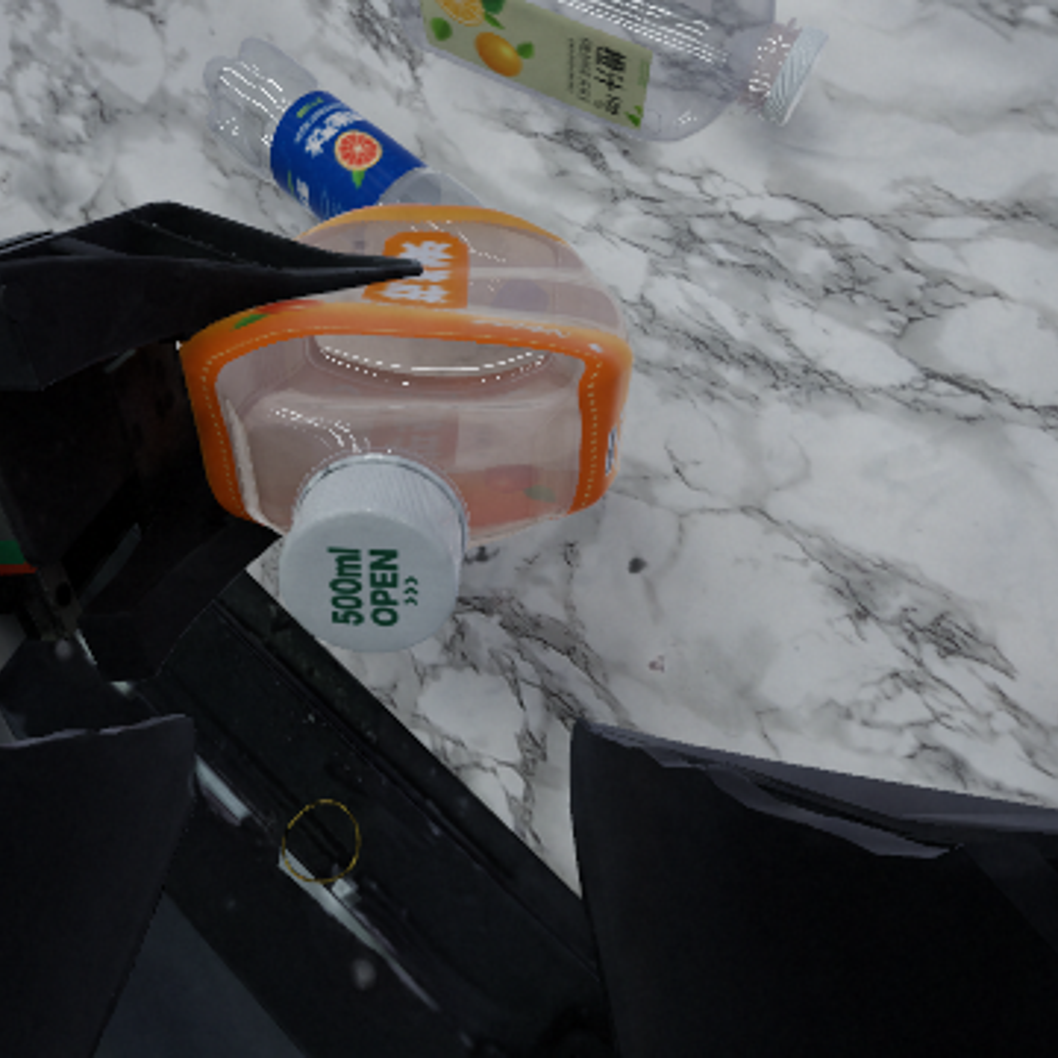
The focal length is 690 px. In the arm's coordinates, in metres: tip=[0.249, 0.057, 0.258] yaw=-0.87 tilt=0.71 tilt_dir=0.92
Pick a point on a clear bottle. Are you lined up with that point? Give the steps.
Clear bottle: pixel (539, 407)
Spot straight below the gripper: (533, 661)
Error right in the image ≈ 0.019 m
Error up in the image ≈ 0.056 m
Image right, in the arm's axes = (cos(yaw), sin(yaw)) = (cos(-0.87), sin(-0.87)) = (0.645, -0.764)
Image up, in the arm's axes = (-sin(yaw), cos(yaw)) = (0.764, 0.645)
Move = error right × image right + error up × image up = 0.019 × (0.645, -0.764) + 0.056 × (0.764, 0.645) = (0.055, 0.022) m
Target = tip + move = (0.249, 0.057) + (0.055, 0.022) = (0.304, 0.079) m
Length of the move = √(0.055² + 0.022²) = 0.059 m
Lined up (within 0.02 m)? 0.059 ≥ 0.02, so no
